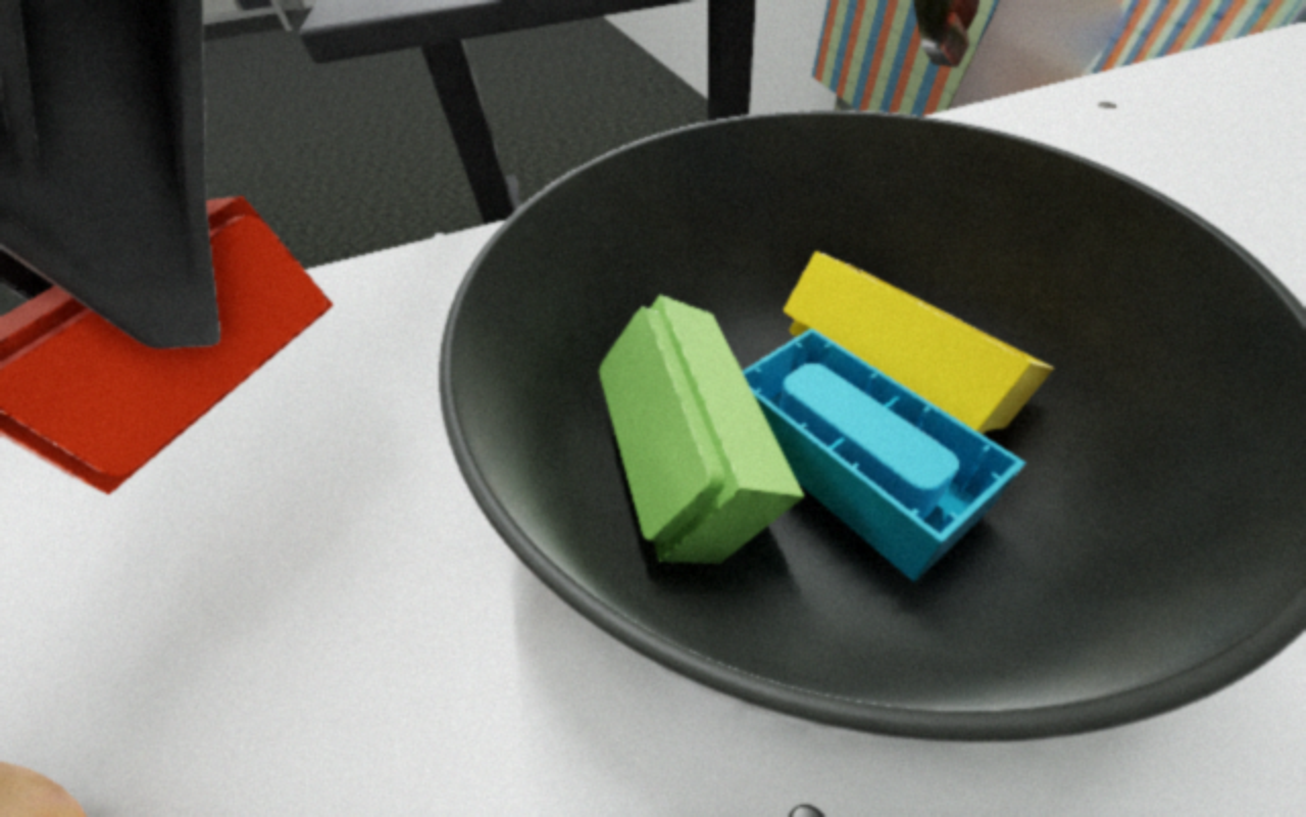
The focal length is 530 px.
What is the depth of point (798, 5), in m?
1.395
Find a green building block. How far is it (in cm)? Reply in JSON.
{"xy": [707, 481], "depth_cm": 10.9}
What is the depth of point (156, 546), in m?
0.161
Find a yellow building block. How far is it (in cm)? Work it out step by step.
Pixel: (919, 356)
Endpoints: (796, 287), (1024, 404)
Apparent span = sqrt((1024 - 796)^2 + (404 - 287)^2) = 256 px
True span: about 6.7 cm
Distance from the camera = focal length * true span / apparent span = 530 * 6.7 / 256 = 13.9 cm
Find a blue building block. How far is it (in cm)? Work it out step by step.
Pixel: (821, 393)
Endpoints: (772, 353), (973, 525)
Apparent span = sqrt((973 - 772)^2 + (525 - 353)^2) = 265 px
True span: about 6.6 cm
Distance from the camera = focal length * true span / apparent span = 530 * 6.6 / 265 = 13.2 cm
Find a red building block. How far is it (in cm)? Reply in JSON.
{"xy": [54, 405], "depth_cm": 9.8}
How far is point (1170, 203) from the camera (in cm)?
12.0
